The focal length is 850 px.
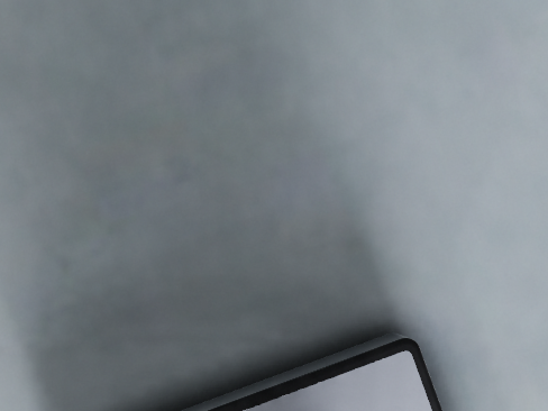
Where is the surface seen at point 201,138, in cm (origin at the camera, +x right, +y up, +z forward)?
(-1.0, 0.9, 11.4)

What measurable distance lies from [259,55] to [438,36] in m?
0.03

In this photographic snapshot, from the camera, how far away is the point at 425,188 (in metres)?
0.12

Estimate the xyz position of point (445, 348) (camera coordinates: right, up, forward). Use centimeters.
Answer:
(2.3, -1.9, 11.4)

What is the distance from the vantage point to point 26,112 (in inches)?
4.42

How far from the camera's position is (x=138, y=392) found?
11.1 centimetres

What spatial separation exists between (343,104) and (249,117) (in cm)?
1.3

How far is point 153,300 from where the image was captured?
112 mm

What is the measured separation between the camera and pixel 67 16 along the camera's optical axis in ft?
0.37

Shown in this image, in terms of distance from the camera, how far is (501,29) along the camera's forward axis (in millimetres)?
118

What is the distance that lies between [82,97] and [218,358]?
3.9cm

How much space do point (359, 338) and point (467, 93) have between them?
0.04m

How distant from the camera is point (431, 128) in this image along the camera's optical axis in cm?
11.6

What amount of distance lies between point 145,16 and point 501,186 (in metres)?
0.05

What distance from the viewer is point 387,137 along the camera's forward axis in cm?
11.5

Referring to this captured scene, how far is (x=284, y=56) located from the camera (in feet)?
0.38

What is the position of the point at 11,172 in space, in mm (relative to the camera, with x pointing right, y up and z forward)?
(-34, 4, 112)
